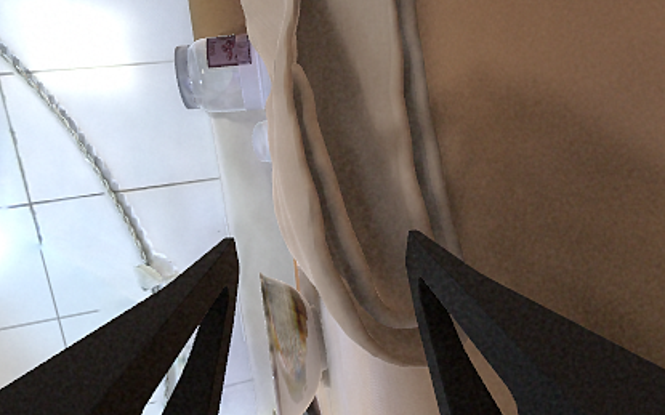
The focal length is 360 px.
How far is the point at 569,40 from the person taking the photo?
7.8 cm

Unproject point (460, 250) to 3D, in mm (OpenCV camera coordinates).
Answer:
(48, 14, 140)

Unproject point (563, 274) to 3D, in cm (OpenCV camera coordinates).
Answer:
(5.9, 1.5, 9.6)

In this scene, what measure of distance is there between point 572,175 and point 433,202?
0.194 ft

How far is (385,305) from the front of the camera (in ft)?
0.439

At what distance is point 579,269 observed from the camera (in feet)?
0.299

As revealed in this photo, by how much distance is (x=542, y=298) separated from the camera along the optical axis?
105 millimetres

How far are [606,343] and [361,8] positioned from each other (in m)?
0.148

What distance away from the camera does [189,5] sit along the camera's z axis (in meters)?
0.651

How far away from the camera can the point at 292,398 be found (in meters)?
0.492

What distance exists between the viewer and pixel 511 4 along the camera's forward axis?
0.091 metres

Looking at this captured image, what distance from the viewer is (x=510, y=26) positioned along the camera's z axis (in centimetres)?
9.3

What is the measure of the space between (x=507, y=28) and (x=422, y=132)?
0.052m
